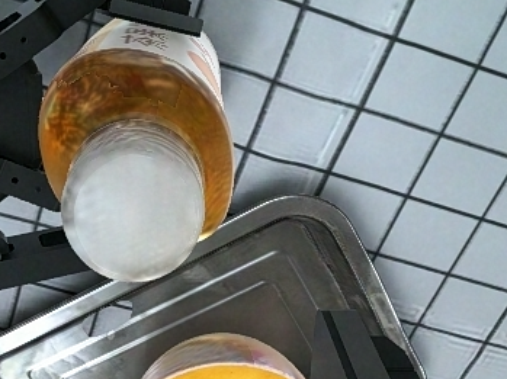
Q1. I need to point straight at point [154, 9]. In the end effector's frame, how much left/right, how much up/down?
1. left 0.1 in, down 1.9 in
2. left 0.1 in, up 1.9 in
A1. 2

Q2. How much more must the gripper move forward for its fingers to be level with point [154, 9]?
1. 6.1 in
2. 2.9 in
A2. 1

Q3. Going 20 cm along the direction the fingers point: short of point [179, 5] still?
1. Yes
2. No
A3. 2

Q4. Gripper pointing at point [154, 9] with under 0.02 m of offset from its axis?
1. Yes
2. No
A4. 2

